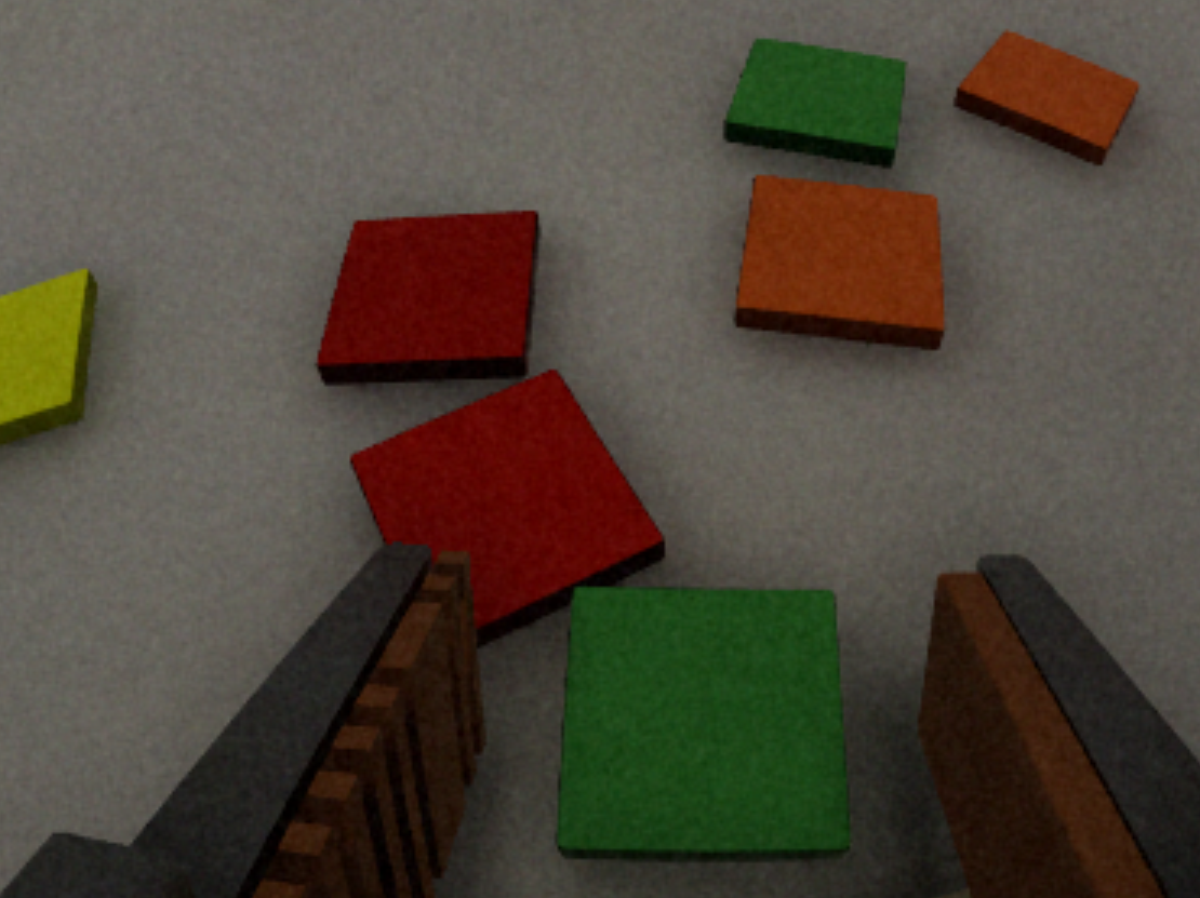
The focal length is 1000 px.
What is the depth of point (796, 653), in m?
0.089
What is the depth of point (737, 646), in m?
0.089
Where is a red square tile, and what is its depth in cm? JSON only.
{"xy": [549, 523], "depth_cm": 9.6}
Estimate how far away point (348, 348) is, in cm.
10.8
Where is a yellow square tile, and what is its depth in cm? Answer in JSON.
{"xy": [14, 354], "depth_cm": 10.6}
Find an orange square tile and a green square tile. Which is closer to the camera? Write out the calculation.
Orange square tile: at (835, 235), depth ≈ 12.3 cm
Green square tile: at (656, 744), depth ≈ 8.3 cm
Comparison: 8.3 < 12.3
Closer: green square tile
